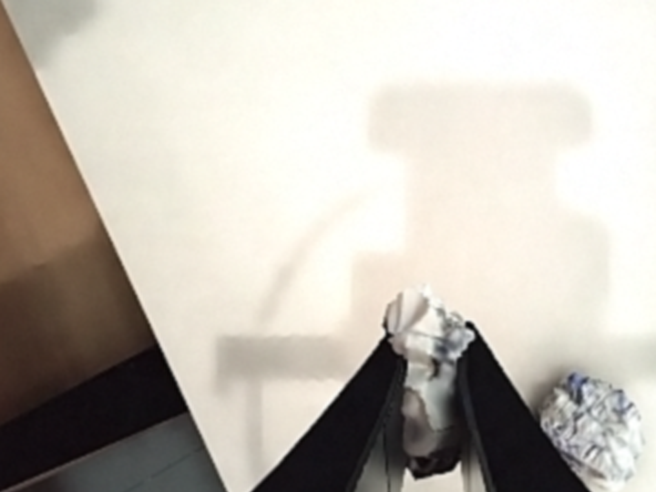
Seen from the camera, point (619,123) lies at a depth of 17.7 centimeters.
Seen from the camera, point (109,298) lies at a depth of 107.0 centimeters.
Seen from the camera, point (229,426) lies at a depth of 21.5 centimeters.
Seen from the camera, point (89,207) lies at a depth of 107.6 centimeters.
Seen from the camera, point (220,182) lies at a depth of 21.5 centimeters.
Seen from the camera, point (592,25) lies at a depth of 17.8 centimeters.
